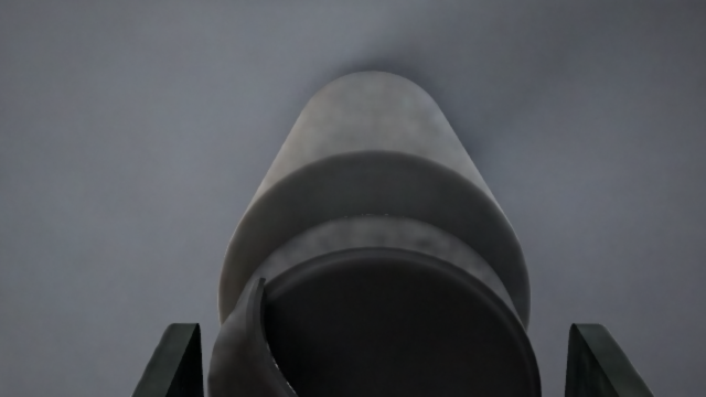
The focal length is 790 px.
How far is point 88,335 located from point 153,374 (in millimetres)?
288

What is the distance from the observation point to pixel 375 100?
0.850 ft

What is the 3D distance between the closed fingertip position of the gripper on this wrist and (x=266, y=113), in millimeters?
221

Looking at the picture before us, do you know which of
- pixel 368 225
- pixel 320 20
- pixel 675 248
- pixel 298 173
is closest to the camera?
pixel 368 225

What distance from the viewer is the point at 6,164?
37.7cm

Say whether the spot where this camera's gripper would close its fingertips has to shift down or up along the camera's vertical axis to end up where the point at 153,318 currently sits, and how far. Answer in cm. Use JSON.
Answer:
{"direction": "down", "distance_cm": 2.8}

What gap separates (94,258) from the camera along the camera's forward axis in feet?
1.27

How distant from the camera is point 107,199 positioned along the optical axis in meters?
0.38

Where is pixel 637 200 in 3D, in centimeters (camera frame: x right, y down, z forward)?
(13.7, 0.1, 37.8)

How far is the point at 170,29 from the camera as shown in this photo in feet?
1.18

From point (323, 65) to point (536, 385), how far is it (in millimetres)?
248

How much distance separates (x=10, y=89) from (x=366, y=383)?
0.966 feet

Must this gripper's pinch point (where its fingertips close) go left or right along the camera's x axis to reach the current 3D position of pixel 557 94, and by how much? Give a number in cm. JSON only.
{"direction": "right", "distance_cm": 8.8}

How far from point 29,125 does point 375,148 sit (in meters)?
0.25

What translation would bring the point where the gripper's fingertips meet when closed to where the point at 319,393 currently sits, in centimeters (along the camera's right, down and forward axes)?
(-1.3, 0.2, -2.8)

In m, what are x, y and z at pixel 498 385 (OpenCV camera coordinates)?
(0.025, 0.033, 0.138)

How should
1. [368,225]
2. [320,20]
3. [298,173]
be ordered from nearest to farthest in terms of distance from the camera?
[368,225]
[298,173]
[320,20]

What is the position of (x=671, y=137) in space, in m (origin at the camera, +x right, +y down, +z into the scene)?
(0.150, -0.029, 0.369)

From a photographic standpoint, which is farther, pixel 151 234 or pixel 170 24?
pixel 151 234

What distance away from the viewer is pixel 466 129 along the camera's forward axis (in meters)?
0.37

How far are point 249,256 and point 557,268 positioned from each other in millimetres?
250

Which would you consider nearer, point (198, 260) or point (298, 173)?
point (298, 173)

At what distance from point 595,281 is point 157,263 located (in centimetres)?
21.7

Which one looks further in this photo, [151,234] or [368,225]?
[151,234]

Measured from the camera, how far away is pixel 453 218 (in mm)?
166

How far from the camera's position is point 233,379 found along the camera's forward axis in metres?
0.12

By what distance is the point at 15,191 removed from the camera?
0.38 m
